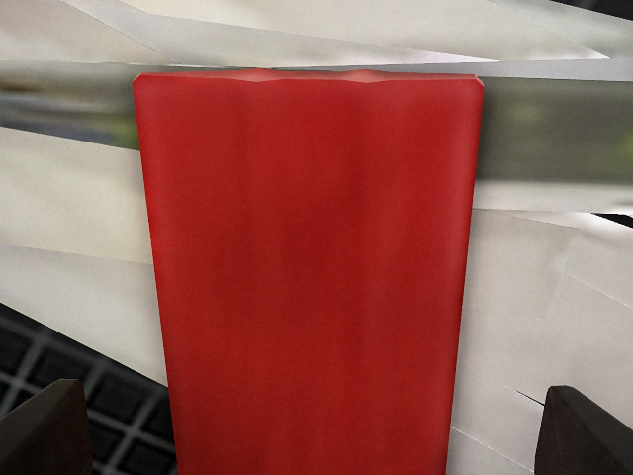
I'd like to know which is nearer the camera: the spot at pixel 505,247 or the spot at pixel 499,450. the spot at pixel 505,247
What's the depth of the spot at pixel 135,274 in this frame? [centimetres] around 13.4 cm
How much is the distance from the spot at pixel 499,450 to the spot at pixel 505,247? [centimetres] around 4.0 cm
